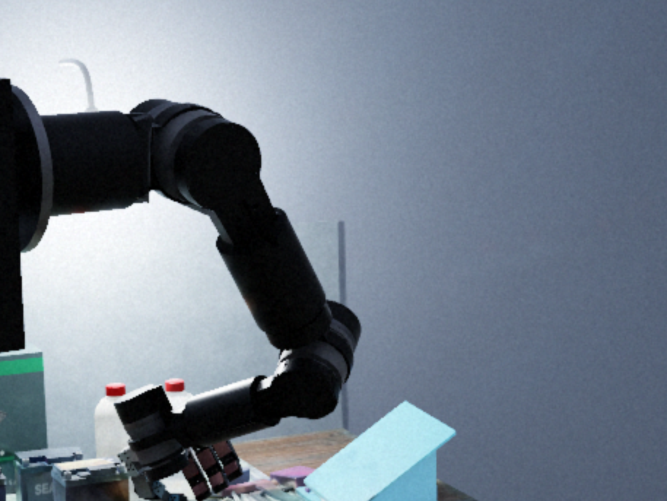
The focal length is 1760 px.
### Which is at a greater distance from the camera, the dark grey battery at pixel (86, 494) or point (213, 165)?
The dark grey battery at pixel (86, 494) sits farther back.

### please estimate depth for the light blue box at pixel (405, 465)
Looks like 2.91 m.

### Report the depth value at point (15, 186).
Estimated at 2.18 m.

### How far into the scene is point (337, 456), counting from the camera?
I'd say 3.09 m.

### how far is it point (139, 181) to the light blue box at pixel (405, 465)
approx 0.83 m

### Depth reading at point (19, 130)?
The depth is 2.22 m.

